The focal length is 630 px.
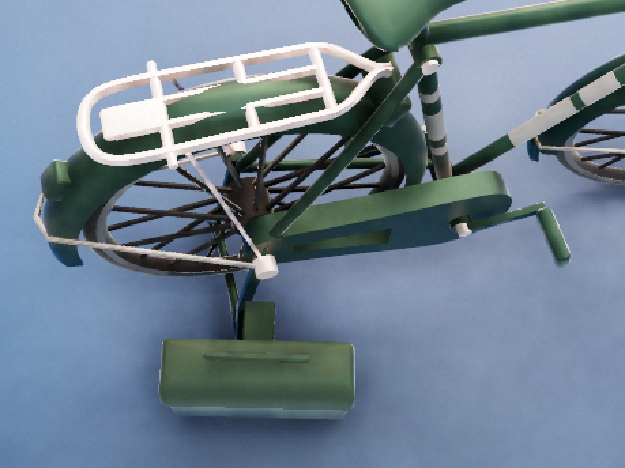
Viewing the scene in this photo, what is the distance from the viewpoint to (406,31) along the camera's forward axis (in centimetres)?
8.1

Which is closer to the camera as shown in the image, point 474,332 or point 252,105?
point 252,105

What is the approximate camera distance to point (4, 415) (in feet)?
0.495

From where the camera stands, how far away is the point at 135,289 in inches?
6.55

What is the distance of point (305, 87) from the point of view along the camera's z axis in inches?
3.90

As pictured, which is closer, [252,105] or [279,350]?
[252,105]

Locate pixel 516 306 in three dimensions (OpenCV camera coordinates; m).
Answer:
(0.055, 0.020, 0.171)

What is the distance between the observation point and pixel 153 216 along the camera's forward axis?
0.126 m

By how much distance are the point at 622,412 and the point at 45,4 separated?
20.5 centimetres

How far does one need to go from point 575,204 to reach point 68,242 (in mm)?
139

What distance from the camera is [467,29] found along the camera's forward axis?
0.096 meters

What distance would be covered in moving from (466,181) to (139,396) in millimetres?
94

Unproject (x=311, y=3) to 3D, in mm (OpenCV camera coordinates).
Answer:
(-1, -74, 208)

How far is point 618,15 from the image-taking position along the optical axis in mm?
212

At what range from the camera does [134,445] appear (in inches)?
5.93

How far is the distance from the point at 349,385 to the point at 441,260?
0.060m

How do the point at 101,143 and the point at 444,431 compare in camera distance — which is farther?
the point at 444,431
